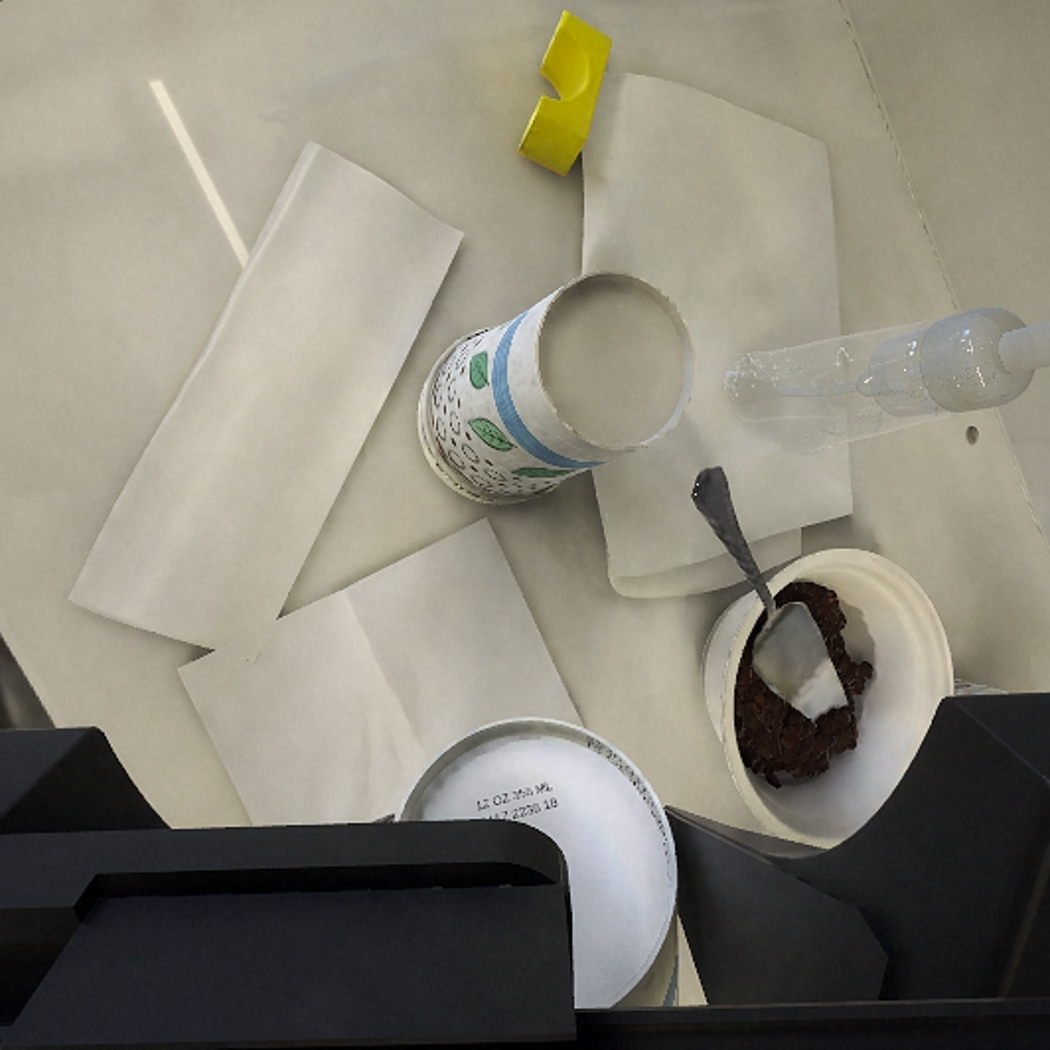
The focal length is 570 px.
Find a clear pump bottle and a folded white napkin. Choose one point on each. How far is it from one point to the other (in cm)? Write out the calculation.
Clear pump bottle: at (800, 387), depth ≈ 30.2 cm
Folded white napkin: at (239, 450), depth ≈ 25.7 cm
Offset across the image ≈ 27.7 cm
Depth offset = 30.2 − 25.7 = 4.5 cm
Straight-line distance = √(offset across the image² + depth offset²) = √(27.7² + 4.5²) = 28.1 cm
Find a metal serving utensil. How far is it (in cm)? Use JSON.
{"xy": [786, 634], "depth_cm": 31.1}
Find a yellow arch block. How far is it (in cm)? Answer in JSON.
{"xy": [575, 60], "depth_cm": 30.2}
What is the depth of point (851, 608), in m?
0.344
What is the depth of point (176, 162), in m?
0.263
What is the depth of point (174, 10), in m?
0.266
